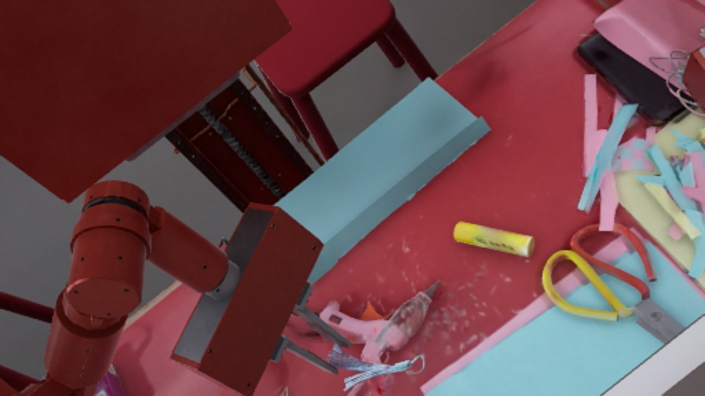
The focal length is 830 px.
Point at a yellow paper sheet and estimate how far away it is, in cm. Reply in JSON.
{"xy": [656, 217], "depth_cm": 92.3}
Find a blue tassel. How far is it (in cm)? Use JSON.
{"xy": [401, 366], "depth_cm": 79.4}
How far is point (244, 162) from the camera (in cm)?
137.9
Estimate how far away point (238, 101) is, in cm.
128.5
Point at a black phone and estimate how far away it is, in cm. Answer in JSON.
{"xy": [640, 90], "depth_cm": 99.9}
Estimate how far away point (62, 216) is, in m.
2.368
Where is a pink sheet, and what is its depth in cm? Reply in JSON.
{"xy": [523, 319], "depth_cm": 92.2}
